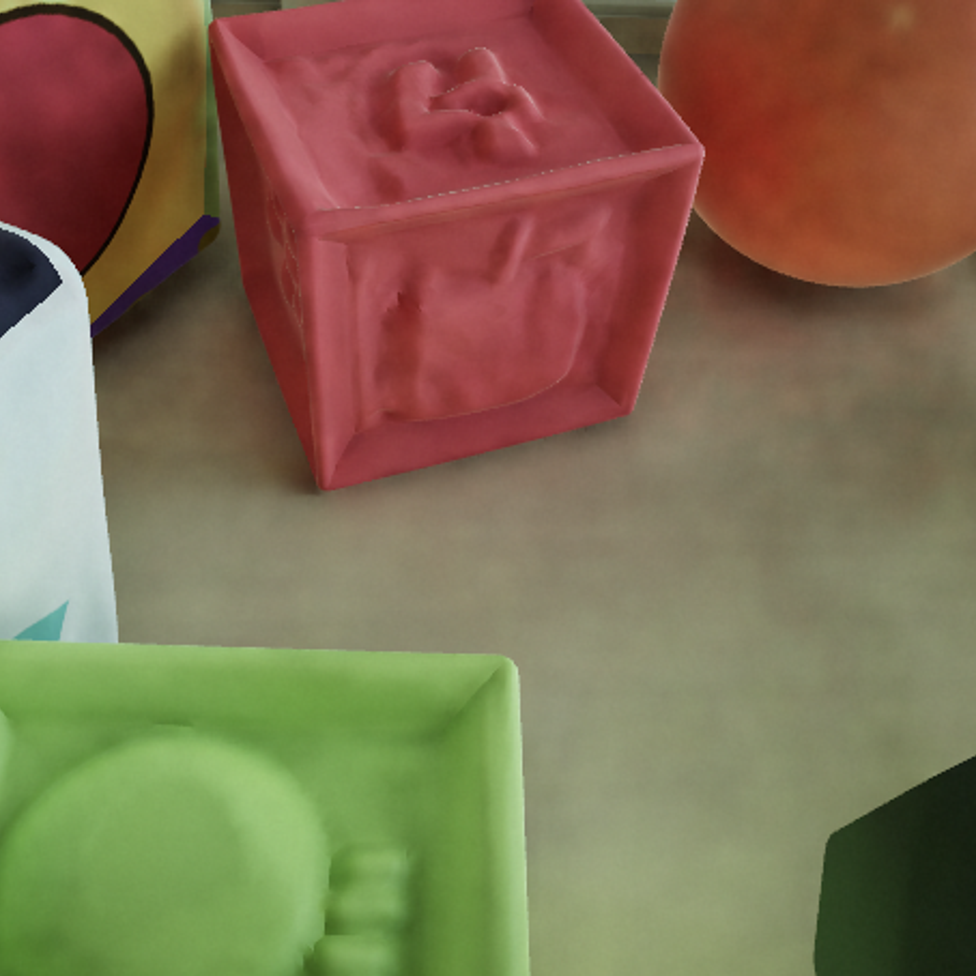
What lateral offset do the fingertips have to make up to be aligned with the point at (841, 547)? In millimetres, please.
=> right: 73 millimetres
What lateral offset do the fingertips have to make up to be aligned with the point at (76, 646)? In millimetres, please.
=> left: 25 millimetres
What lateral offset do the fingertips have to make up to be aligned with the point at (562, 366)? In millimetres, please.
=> right: 28 millimetres
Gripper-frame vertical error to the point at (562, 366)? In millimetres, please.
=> up: 19 millimetres
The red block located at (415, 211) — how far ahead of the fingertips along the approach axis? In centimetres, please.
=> 8.2 centimetres
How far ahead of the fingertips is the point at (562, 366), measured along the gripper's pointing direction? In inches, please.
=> 4.4 inches
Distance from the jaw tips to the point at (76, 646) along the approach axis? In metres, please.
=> 0.026 metres
